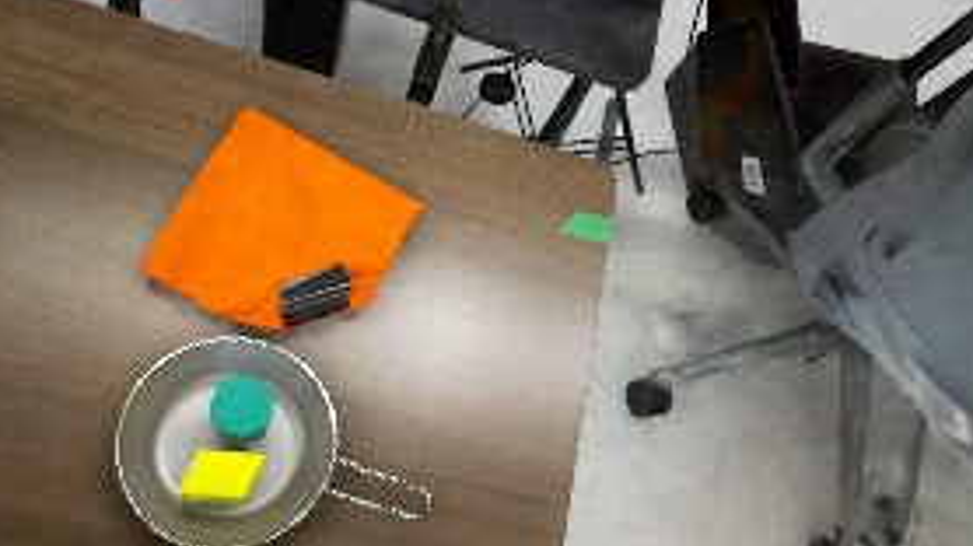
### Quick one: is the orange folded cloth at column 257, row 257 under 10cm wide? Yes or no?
no

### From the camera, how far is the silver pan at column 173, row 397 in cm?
about 56.4cm

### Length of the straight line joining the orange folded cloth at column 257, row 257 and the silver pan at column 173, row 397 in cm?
about 10.9cm

